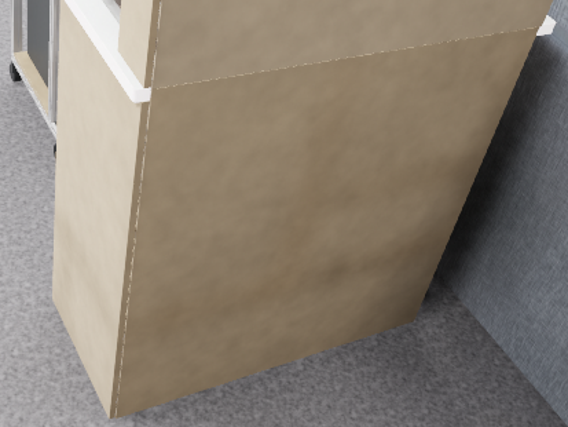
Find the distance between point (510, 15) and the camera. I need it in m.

Approx. 1.28 meters

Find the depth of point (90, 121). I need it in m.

Approx. 1.22 meters

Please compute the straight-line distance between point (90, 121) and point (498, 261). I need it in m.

Approx. 0.82 meters

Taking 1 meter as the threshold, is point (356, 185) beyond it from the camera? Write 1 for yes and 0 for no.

1

